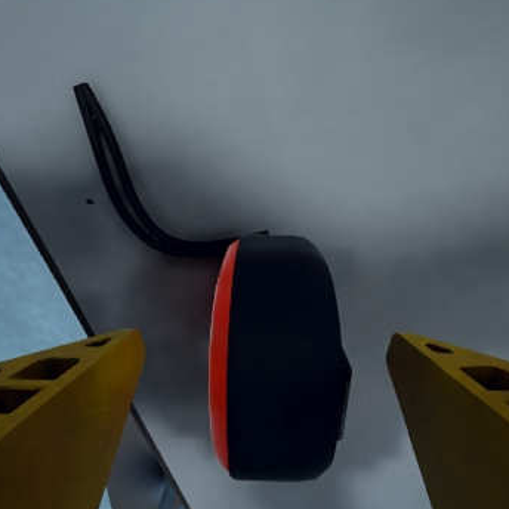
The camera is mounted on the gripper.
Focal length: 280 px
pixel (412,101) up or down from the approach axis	Up
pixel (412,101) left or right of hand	Right
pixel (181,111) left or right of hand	Left
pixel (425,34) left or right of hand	Right
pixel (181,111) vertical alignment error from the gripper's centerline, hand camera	Up 67mm
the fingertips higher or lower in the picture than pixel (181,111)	Lower
